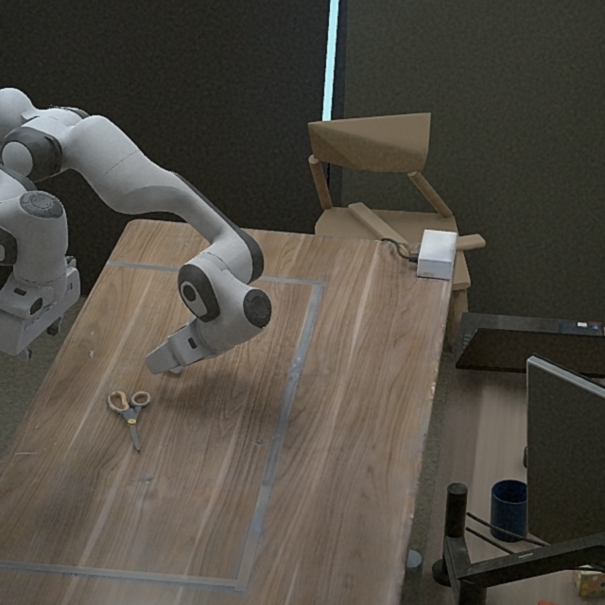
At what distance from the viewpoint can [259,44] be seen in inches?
196.18

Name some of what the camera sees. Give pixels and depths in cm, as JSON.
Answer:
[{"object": "wooden chair", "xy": [347, 149], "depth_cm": 470.4}, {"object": "white power box", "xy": [430, 261], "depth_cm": 376.6}]

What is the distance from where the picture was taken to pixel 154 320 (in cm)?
361.2

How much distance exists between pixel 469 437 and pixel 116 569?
0.919 m

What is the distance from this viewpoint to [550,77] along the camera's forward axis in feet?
16.062

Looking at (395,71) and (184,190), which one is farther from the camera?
(395,71)

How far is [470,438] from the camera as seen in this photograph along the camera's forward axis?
3.549 meters

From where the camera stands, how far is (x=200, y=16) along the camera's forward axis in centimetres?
496.7

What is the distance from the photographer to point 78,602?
2830 millimetres

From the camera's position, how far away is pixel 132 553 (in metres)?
2.943

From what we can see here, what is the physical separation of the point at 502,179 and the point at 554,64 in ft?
1.220

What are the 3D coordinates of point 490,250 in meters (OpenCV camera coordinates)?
(0.542, -0.152, 5.177)

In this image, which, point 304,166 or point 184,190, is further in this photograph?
point 304,166

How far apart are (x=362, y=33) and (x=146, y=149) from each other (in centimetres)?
73.9

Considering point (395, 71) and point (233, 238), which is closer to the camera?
point (233, 238)

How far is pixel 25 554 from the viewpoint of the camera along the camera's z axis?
2.936 meters

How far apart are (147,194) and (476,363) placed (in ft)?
2.933

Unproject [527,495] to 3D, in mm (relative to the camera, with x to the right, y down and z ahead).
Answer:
(381, 327, 3027)
